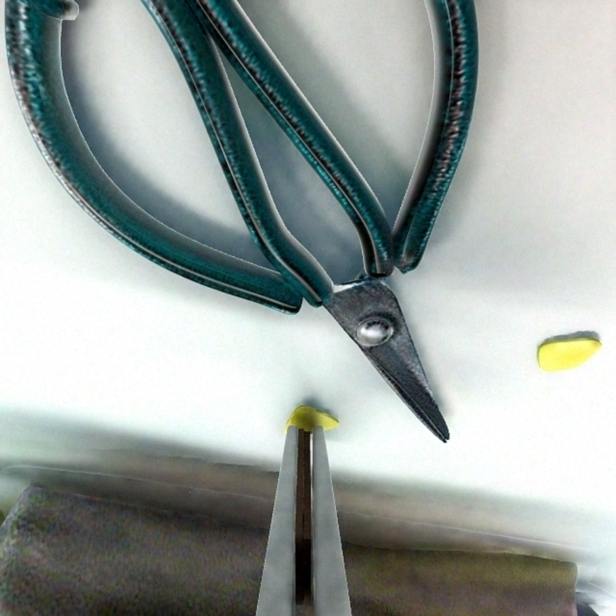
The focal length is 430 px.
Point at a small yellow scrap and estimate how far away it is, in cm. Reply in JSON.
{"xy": [584, 348], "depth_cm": 14.4}
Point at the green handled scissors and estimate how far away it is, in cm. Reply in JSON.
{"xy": [379, 337], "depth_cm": 13.0}
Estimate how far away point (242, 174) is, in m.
0.101
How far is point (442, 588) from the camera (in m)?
0.209
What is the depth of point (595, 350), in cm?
14.5
